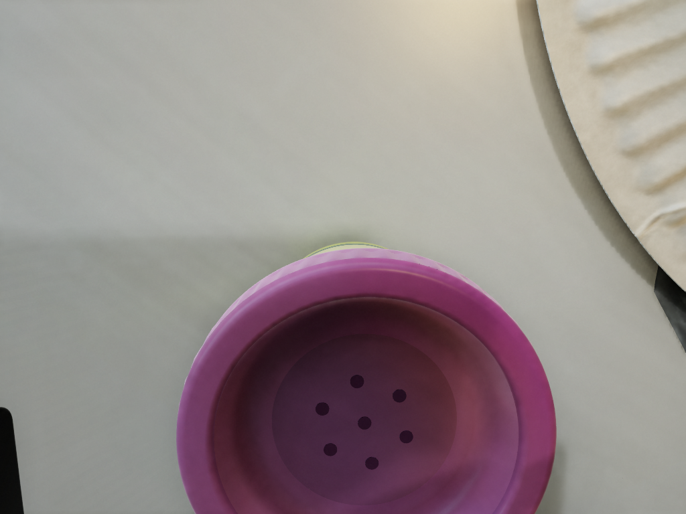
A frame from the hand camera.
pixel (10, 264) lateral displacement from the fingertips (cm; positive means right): -7.7
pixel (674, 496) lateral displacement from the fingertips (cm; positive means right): 8.0
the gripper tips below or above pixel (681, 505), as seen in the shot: above
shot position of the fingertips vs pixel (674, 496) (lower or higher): higher
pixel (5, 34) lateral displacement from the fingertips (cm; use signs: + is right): -7.3
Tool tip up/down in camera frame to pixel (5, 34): up
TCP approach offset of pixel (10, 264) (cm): 4.6
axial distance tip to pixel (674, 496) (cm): 4.8
